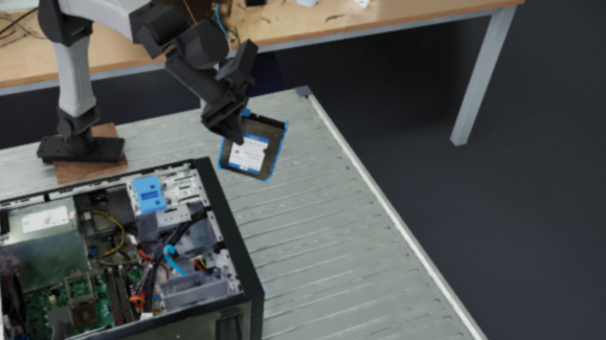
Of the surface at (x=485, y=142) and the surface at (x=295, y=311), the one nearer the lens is the surface at (x=295, y=311).
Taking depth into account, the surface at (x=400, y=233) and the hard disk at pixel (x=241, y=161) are 0.4m apart.
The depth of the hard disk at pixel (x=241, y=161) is 1.1m.
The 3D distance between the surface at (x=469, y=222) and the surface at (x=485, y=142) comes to 0.5m.
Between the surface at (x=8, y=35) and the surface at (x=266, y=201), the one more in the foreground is the surface at (x=266, y=201).
